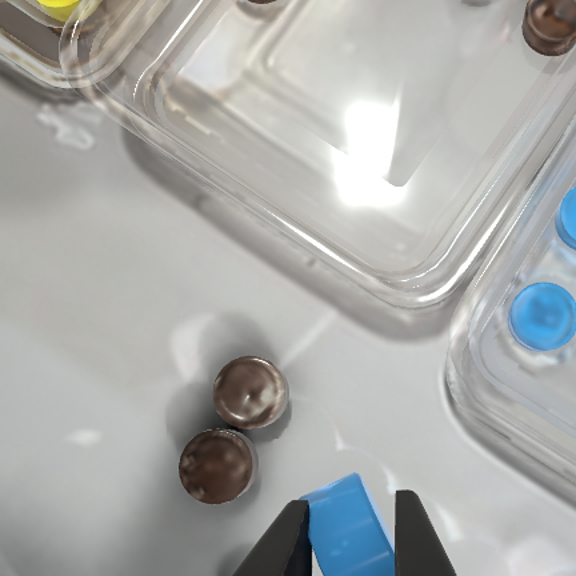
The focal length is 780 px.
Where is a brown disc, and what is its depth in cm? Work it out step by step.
Pixel: (203, 470)
Opposite edges: (181, 483), (254, 447)
Size in pixels = √((254 - 181)² + (483 - 447)²) = 81 px
Actual size ≈ 2.1 cm
Depth = focal length × actual size / size in pixels = 780 × 2.1 / 81 = 20.2 cm
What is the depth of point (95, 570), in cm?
21.2
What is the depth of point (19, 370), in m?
0.22
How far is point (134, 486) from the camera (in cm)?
21.6
